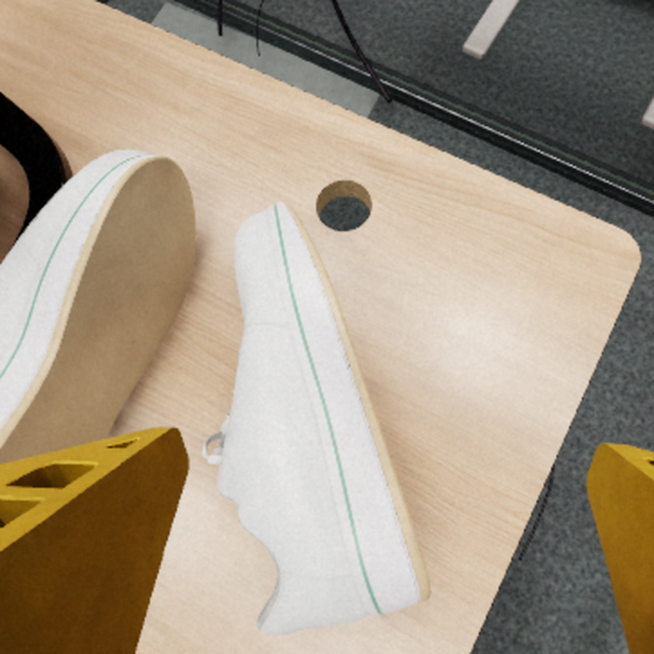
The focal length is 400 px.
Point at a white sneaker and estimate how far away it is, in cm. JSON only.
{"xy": [336, 548], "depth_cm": 21.7}
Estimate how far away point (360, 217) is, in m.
1.003
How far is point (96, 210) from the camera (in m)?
0.247
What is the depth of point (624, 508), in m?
0.080
